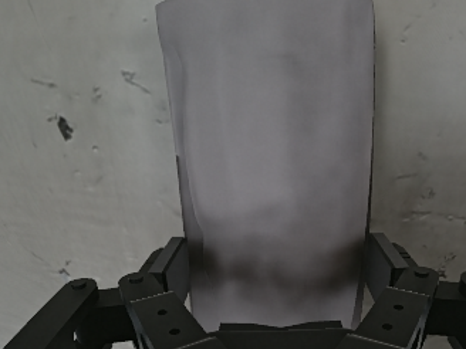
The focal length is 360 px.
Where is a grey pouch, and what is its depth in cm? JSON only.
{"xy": [260, 161], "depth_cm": 12.9}
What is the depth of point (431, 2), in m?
0.168
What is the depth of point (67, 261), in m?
0.206
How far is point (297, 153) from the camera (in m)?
0.130
